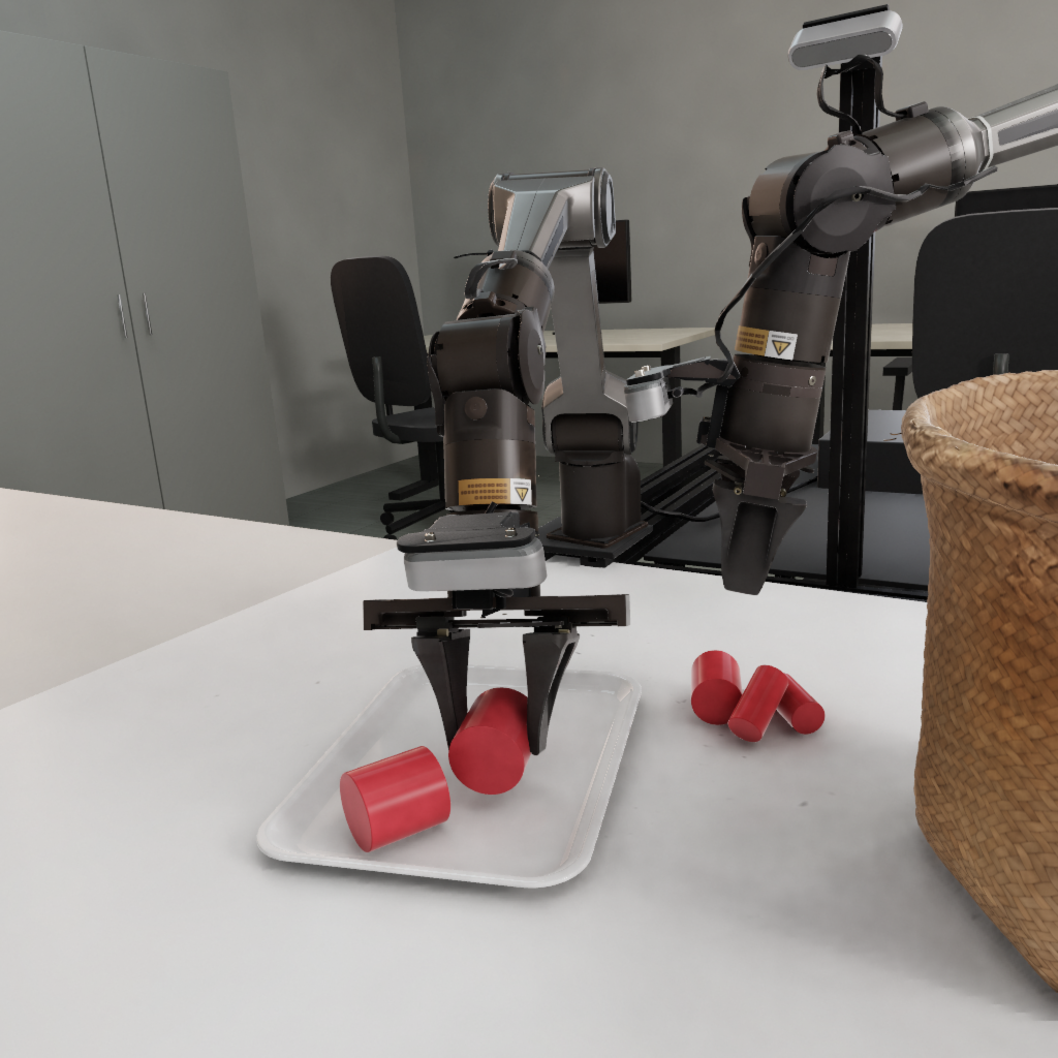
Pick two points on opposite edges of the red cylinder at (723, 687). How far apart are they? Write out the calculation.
Actual size ≈ 3.4 cm
Edge pixels: (691, 687), (741, 687)
Size in pixels = 741 − 691 = 50 px
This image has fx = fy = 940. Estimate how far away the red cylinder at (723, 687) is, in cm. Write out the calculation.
Depth = focal length × actual size / size in pixels = 940 × 3.4 / 50 = 63.9 cm
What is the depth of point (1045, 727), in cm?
37.1
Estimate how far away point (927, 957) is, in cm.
43.3
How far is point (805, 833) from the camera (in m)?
0.53
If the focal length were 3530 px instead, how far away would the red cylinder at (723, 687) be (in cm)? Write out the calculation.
Depth = focal length × actual size / size in pixels = 3530 × 3.4 / 50 = 240.0 cm
